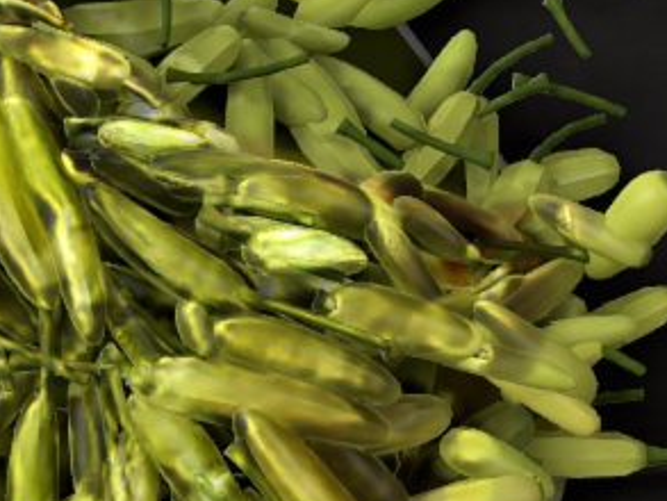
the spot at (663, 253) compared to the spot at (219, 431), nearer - the spot at (219, 431)
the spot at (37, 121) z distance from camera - 31.0 cm
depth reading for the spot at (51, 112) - 31.5 cm
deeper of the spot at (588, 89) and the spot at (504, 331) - the spot at (588, 89)
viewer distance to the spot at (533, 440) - 34.3 cm
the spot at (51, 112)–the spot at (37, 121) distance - 0.5 cm
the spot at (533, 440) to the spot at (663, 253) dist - 6.3 cm
